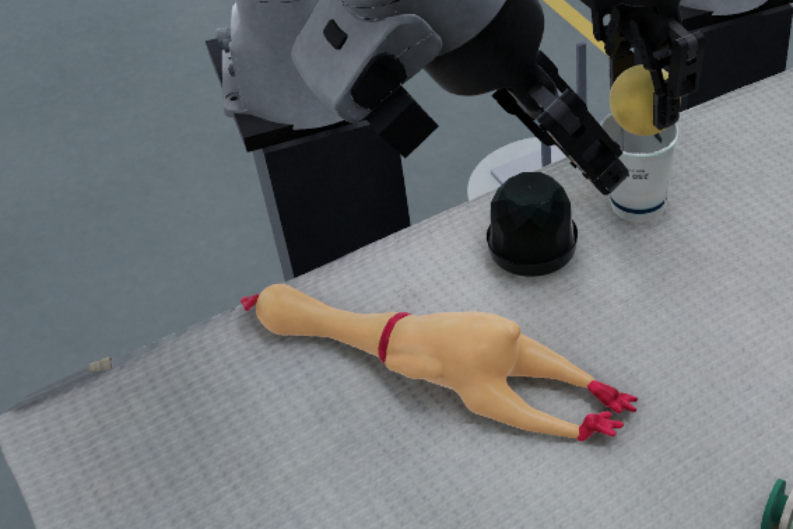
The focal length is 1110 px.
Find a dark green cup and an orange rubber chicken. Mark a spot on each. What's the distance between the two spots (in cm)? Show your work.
Dark green cup: at (525, 224), depth ≈ 94.4 cm
Orange rubber chicken: at (455, 356), depth ≈ 84.7 cm
Offset across the image ≈ 10.9 cm
Depth offset = 94.4 − 84.7 = 9.7 cm
Distance = √(offset across the image² + depth offset²) = √(10.9² + 9.7²) = 14.6 cm
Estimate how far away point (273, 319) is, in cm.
91.6
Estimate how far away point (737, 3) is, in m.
1.289
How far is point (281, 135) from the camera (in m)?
1.137
